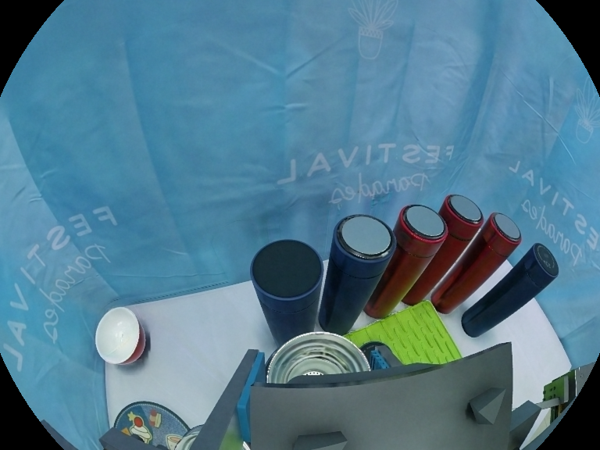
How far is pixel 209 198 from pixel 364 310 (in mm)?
313

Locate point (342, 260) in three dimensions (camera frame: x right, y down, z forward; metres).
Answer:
(0.039, 0.033, 0.203)

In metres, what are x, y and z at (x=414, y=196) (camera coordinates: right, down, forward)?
(0.236, -0.059, 0.420)

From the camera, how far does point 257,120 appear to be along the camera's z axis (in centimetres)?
23.6

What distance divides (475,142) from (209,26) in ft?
1.84

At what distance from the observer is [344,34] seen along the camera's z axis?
0.20m

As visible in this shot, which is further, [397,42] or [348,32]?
[397,42]

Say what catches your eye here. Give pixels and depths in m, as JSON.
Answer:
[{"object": "red thermos", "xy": [473, 273], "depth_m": 0.267}, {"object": "dark blue thermos", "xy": [505, 301], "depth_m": 0.232}]

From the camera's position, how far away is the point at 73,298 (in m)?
0.24

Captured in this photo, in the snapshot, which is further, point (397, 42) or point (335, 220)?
point (335, 220)

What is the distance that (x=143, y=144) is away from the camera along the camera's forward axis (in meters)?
0.20

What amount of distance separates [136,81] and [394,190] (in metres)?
0.44

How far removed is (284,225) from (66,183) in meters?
0.35

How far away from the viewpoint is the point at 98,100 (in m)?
0.14

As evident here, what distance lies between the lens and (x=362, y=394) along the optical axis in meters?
0.01

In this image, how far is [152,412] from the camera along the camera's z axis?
21.9 cm

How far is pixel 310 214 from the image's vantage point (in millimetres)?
377

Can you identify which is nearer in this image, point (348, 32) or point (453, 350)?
point (348, 32)
